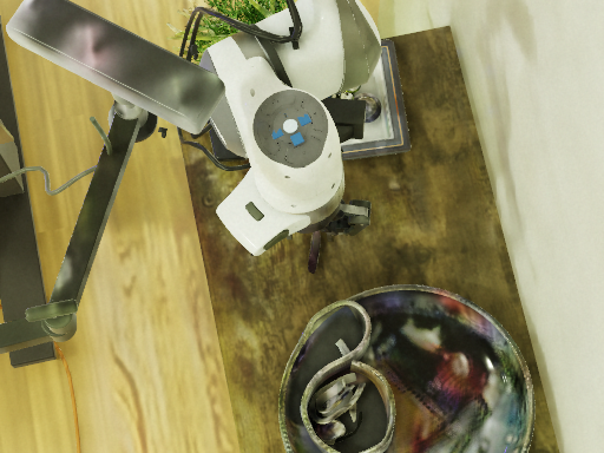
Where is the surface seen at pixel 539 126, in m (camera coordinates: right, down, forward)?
(0.231, -0.097, 1.417)

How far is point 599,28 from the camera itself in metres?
1.140

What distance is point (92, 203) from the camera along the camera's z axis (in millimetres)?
1180

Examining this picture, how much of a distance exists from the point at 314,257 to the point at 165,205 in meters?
0.863

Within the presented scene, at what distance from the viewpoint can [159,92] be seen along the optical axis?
3.574 feet

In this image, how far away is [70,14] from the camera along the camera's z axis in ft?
3.656

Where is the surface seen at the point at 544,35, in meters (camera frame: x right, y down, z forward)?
(0.220, -0.173, 1.324)

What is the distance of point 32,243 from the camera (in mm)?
2410

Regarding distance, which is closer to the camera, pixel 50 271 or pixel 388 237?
pixel 388 237

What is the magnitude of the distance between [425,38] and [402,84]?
0.066 meters

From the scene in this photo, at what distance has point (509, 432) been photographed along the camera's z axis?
5.269 feet

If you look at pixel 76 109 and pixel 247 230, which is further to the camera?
pixel 76 109

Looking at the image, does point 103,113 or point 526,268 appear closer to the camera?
point 526,268

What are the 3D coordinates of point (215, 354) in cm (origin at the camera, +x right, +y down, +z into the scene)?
(-14.4, 21.3, 242.7)

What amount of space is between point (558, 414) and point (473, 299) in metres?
0.165

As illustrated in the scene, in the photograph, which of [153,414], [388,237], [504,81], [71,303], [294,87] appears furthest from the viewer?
[153,414]

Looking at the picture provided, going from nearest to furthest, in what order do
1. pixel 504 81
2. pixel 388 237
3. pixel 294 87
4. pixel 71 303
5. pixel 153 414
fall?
pixel 71 303, pixel 294 87, pixel 504 81, pixel 388 237, pixel 153 414

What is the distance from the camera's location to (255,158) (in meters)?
1.345

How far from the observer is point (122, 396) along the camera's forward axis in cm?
240.9

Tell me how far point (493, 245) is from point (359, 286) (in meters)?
0.163

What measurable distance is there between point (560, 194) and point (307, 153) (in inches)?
9.88

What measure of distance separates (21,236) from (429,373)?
0.993 metres

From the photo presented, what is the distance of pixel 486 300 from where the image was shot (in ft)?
5.494
